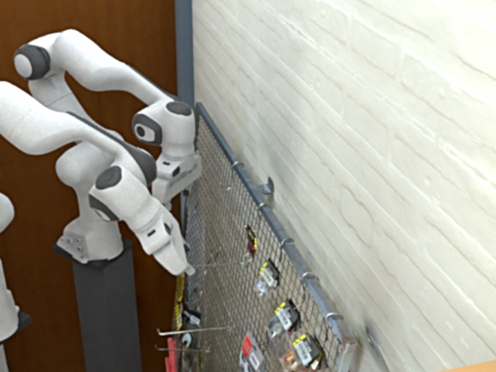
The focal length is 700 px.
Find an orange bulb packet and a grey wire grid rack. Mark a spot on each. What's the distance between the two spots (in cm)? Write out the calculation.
Orange bulb packet: pixel (289, 363), depth ≈ 135.5 cm
Grey wire grid rack: pixel (313, 289), depth ≈ 141.1 cm
Gap across the image ≈ 14.5 cm
Depth gap = 141.1 − 135.5 = 5.6 cm
Distance = √(gap across the image² + depth gap²) = √(14.5² + 5.6²) = 15.5 cm
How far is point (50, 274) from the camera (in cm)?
282.9
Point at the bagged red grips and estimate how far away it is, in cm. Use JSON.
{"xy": [172, 365], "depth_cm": 245.8}
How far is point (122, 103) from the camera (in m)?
2.557
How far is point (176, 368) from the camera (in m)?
2.451
